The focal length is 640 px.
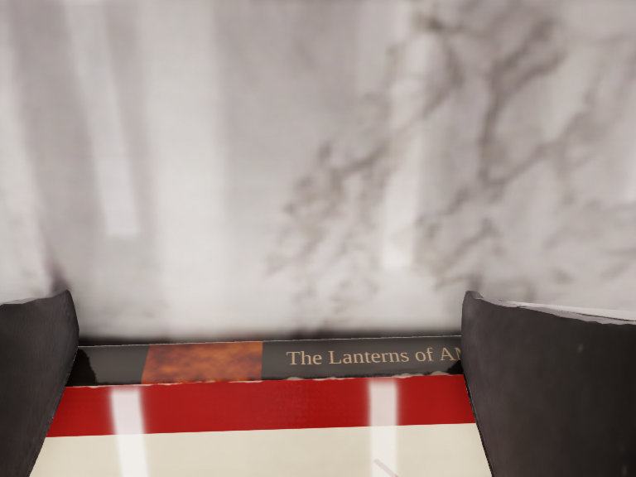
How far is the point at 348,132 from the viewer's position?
0.379 ft

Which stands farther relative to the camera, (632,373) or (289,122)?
(289,122)

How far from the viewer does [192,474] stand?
140mm

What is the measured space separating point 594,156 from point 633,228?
19 millimetres

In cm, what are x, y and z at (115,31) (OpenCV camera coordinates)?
(-3.3, -3.4, 10.5)

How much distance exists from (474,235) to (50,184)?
81 mm

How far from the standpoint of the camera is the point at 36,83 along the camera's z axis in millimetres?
109

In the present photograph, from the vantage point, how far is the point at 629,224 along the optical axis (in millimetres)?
127

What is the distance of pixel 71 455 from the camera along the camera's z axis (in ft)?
0.447

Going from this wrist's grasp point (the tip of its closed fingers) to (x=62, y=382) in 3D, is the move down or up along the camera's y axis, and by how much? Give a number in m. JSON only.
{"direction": "down", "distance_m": 0.019}

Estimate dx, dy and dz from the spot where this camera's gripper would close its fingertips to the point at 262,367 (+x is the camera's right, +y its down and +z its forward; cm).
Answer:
(-0.1, 1.7, 0.5)

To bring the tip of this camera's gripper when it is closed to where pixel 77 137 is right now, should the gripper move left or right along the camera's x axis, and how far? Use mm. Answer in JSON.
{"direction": "left", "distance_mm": 33}

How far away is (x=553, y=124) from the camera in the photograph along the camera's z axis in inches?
4.55

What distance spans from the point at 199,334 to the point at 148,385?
0.015 metres

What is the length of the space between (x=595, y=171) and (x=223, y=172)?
6.9 cm

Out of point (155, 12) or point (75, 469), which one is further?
point (75, 469)

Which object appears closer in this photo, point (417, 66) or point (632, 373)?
point (632, 373)

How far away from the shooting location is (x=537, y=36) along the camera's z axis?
0.354 ft

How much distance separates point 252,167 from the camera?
118mm

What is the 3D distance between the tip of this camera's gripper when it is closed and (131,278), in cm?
2.8

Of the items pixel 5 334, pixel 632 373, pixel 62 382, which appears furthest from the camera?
pixel 62 382

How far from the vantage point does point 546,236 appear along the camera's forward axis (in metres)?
0.127

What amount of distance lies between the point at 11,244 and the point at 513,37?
0.100 metres

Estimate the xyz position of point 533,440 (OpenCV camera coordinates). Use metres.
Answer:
(0.031, 0.029, 0.091)

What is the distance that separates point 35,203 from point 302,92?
0.055m

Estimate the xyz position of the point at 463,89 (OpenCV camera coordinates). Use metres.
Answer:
(0.025, -0.026, 0.112)

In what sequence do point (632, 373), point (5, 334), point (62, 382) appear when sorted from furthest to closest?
point (62, 382) > point (5, 334) > point (632, 373)
